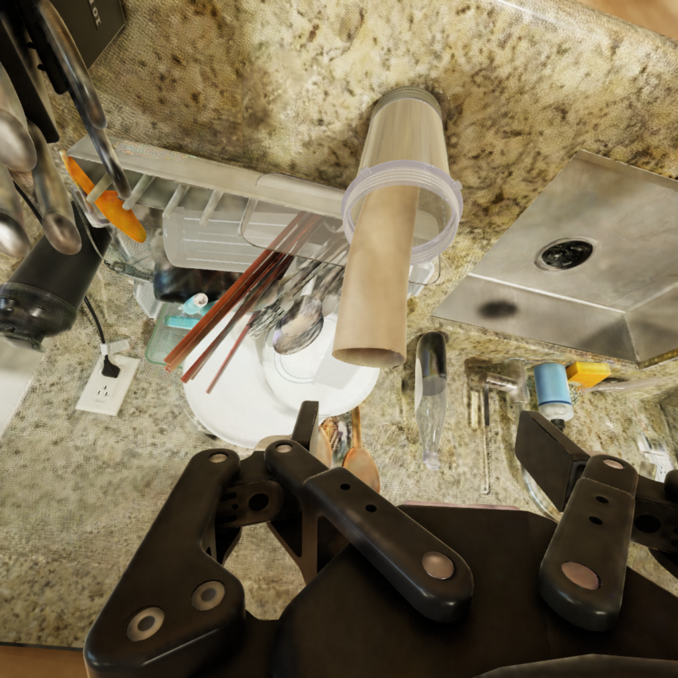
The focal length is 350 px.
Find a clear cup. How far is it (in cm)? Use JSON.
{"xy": [394, 149], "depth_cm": 29.2}
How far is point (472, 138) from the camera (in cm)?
38.6
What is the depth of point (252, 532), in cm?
60.9
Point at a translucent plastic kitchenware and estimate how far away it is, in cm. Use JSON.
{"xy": [259, 229], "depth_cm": 36.4}
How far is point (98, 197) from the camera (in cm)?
37.7
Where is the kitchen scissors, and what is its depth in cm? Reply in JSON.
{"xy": [87, 102], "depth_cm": 18.8}
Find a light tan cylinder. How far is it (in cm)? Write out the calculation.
Position in the image: (375, 273)
Opposite edges: (344, 272), (408, 277)
Size in the image = √((408 - 344)² + (277 - 272)²) = 64 px
Real size ≈ 5.1 cm
Distance = focal length × real size / size in the image = 350 × 5.1 / 64 = 27.9 cm
